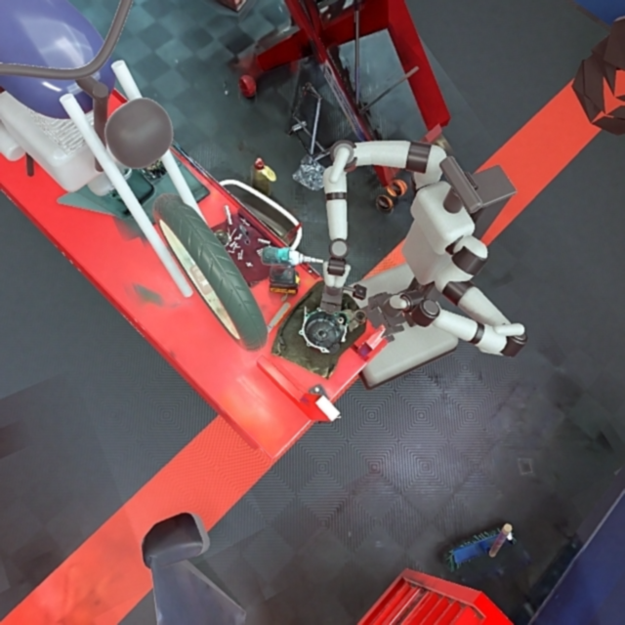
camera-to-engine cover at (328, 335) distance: 2.14 m
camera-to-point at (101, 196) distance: 2.23 m
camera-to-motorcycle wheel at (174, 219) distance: 1.64 m
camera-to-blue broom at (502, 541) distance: 2.06 m
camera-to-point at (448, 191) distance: 1.71 m
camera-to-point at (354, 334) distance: 2.15 m
